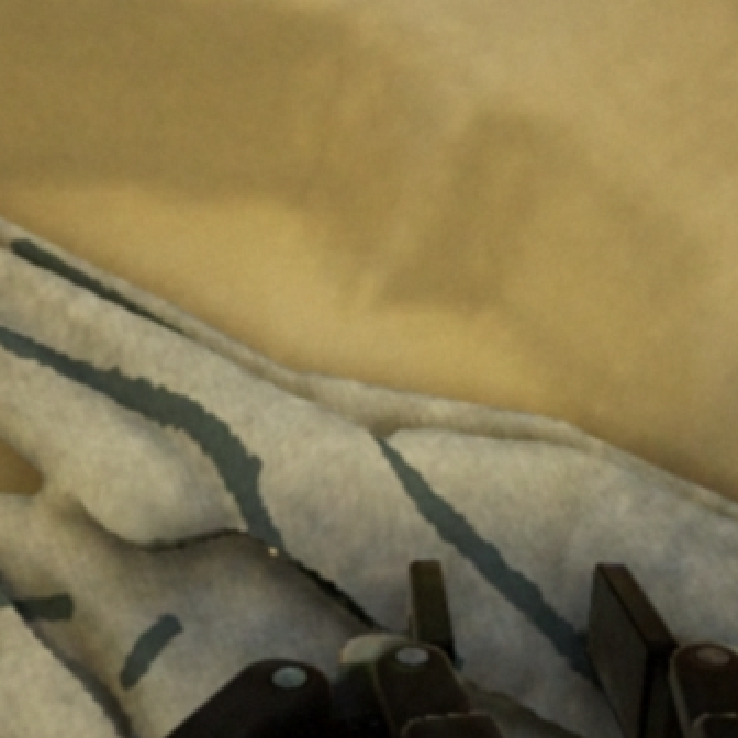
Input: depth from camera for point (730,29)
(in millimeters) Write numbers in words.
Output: two hundred forty-one millimetres
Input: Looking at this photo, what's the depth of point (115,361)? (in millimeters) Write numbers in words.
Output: two hundred four millimetres
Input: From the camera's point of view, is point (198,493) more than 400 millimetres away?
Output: no
